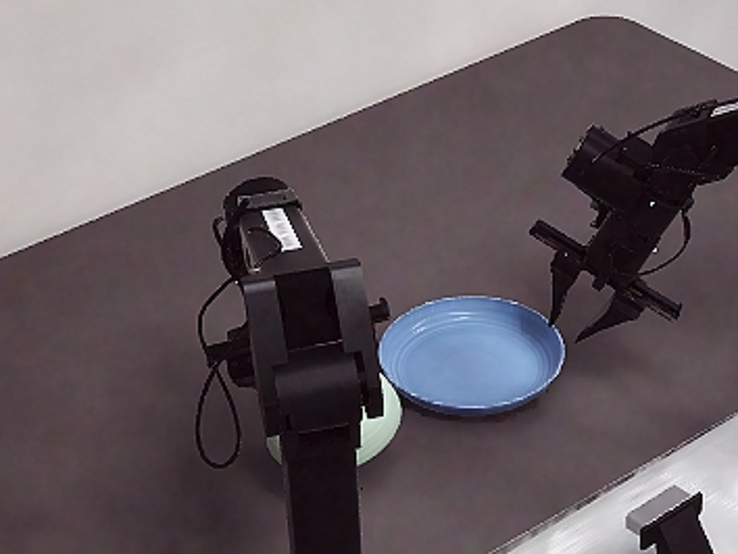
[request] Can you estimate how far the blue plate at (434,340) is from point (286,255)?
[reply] 0.66 metres
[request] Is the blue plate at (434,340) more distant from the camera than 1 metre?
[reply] yes
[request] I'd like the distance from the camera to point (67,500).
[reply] 1.83 metres
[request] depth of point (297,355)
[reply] 1.32 metres
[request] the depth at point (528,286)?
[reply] 2.11 metres
